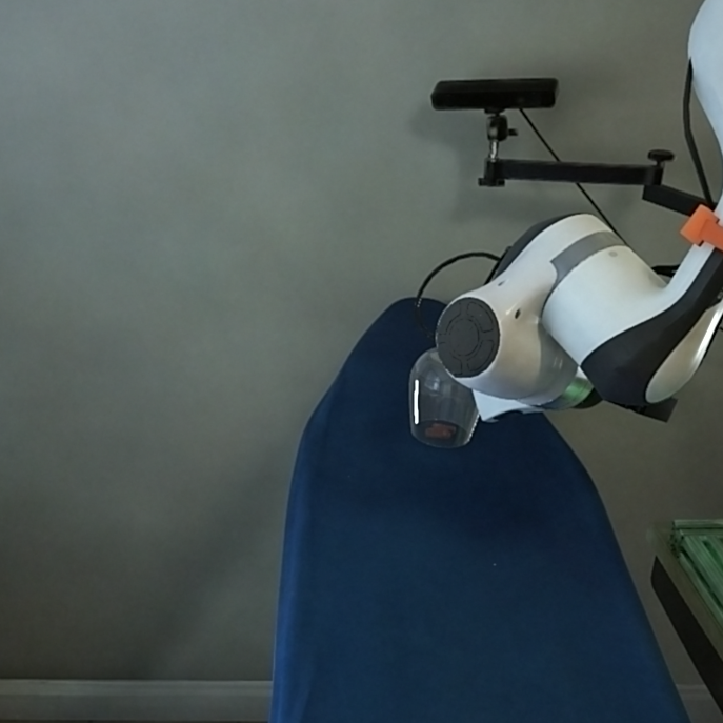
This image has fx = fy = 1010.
How do point 618,702 and point 268,504 compare, which is closer to the camera? Tell me briefly.
point 618,702

Depth of point 240,233 from the viewer, in m? Tell me briefly.
Roughly 1.58 meters from the viewpoint.

Tell me how far into the scene point 330,234 sits, measured from the camera. I need it in m. Tell me briefly.
Around 1.59 meters.

Which of point 117,264 and point 364,593 is at the front, depth-wise? Tell me briefly.
Point 364,593 is closer.

